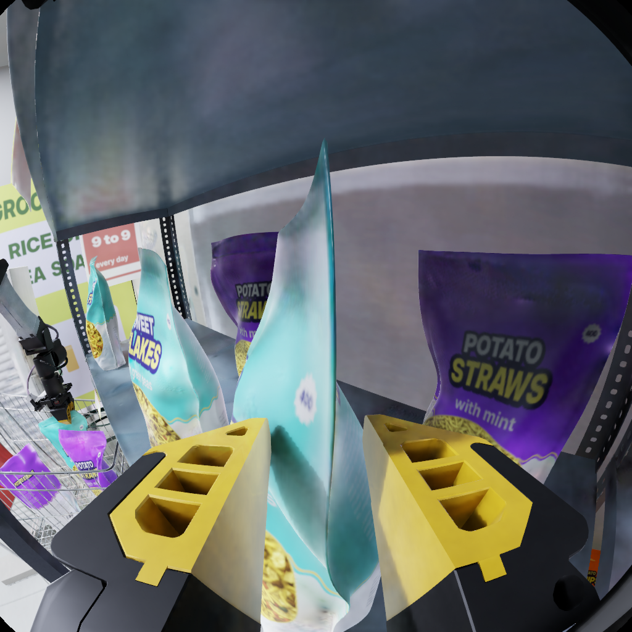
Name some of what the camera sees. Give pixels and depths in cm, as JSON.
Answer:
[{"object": "wire shopping cart", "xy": [15, 445], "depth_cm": 59.9}, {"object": "teal snack bag", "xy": [181, 406], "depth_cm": 26.8}, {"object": "purple snack bag", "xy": [79, 449], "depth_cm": 53.0}]

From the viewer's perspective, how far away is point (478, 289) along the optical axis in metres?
0.229

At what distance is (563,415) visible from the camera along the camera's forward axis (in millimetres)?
161

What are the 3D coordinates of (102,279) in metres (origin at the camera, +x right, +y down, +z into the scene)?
(-0.497, -0.084, 0.576)

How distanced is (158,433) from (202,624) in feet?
1.034

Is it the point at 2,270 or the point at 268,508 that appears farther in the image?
the point at 2,270

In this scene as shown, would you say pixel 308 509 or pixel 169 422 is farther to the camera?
pixel 169 422

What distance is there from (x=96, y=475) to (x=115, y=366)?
0.290 meters

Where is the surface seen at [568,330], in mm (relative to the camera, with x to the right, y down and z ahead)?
(176, 10, 158)

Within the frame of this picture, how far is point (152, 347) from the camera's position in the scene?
27.8cm

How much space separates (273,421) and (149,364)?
0.776 feet

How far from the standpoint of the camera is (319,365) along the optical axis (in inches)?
2.71

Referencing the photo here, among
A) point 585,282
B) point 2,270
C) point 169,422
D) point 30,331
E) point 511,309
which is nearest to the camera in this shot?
point 585,282

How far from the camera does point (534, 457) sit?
6.94 inches

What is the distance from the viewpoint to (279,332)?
4.24 inches

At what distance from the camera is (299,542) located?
114mm

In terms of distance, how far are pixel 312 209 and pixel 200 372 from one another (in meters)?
0.245

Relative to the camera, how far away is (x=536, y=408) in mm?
170
